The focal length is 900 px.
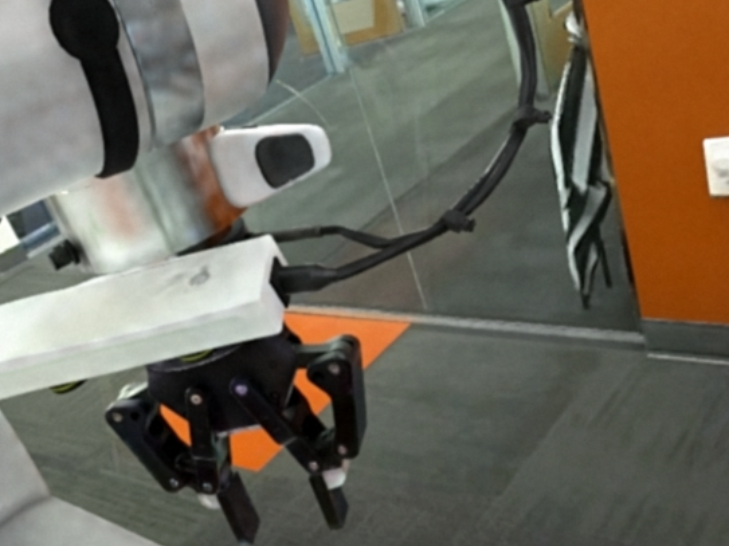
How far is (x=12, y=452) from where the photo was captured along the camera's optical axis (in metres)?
1.421

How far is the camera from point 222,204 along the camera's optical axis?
0.406m

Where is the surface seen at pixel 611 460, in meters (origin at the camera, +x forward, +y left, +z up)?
(1.749, -0.487, -0.372)

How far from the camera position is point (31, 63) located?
27.1 centimetres

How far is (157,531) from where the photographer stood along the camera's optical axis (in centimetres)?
199.6

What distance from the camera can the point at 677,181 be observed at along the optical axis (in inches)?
70.79

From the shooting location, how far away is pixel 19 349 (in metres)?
0.355

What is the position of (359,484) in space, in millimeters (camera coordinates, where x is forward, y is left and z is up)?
(1926, 12, -462)

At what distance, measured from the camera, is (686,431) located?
5.775ft

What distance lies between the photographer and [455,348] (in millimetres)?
2325

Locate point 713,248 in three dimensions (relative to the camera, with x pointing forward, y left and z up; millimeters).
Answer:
(1821, -705, 46)

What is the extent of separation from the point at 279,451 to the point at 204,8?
6.310 feet

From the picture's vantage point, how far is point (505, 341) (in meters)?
2.280
